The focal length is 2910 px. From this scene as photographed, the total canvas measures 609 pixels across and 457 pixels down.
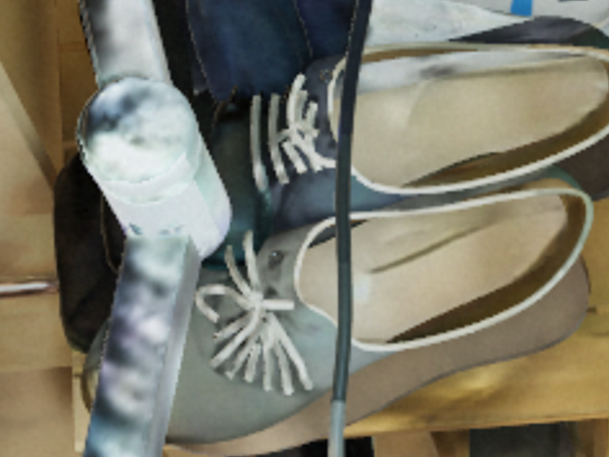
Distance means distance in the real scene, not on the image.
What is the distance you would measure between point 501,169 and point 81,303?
0.705ft

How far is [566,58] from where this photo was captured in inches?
56.17

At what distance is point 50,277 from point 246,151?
0.207m

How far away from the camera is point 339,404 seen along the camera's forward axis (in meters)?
0.756

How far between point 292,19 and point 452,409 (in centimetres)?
20.1

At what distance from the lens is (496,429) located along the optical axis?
1.827 meters

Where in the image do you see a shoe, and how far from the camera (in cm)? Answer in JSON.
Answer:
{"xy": [427, 132], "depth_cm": 142.3}

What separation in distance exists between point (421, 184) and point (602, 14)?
0.135 metres

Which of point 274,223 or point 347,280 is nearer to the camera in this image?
point 347,280

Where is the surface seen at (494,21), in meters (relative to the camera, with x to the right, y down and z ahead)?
(0.092, -0.100, 1.408)

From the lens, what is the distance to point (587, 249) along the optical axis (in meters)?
1.413

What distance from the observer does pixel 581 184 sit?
4.664ft

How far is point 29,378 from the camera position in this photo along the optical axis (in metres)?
1.893

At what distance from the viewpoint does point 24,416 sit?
6.187 feet

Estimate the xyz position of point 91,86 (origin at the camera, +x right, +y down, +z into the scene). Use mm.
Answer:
(-107, -71, 1464)

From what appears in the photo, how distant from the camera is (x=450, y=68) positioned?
1.424m

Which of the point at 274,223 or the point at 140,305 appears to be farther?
the point at 274,223
